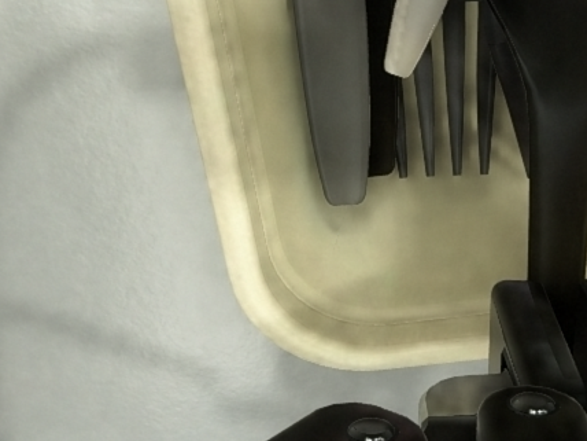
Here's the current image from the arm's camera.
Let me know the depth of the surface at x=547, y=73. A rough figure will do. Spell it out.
Six inches

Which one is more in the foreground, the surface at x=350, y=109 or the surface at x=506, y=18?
The surface at x=506, y=18

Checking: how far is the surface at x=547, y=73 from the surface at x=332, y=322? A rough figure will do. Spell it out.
Three inches

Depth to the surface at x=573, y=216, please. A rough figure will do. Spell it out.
Six inches

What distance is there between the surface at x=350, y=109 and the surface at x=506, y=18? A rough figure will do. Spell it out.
Three inches

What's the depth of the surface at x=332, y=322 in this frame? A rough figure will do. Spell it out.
Nine inches

